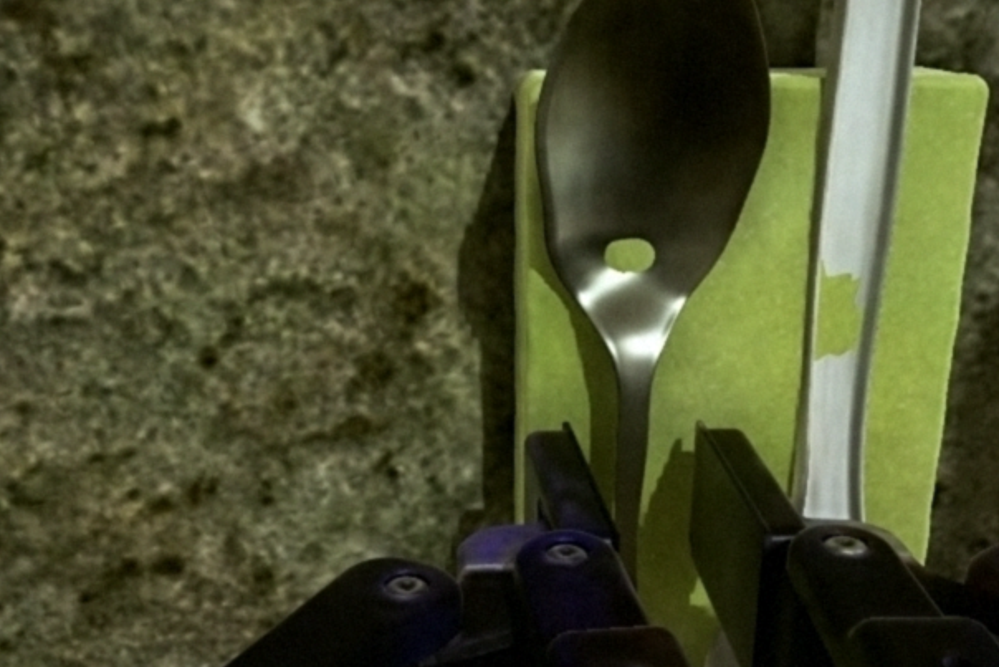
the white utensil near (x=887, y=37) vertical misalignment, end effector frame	up by 6.7cm
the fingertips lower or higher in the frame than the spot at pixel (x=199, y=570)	higher
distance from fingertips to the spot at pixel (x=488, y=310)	4.0cm
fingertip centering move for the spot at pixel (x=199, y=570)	left by 7.3cm / down by 2.8cm
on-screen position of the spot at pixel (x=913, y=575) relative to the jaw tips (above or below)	below
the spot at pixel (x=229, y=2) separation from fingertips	9.7cm
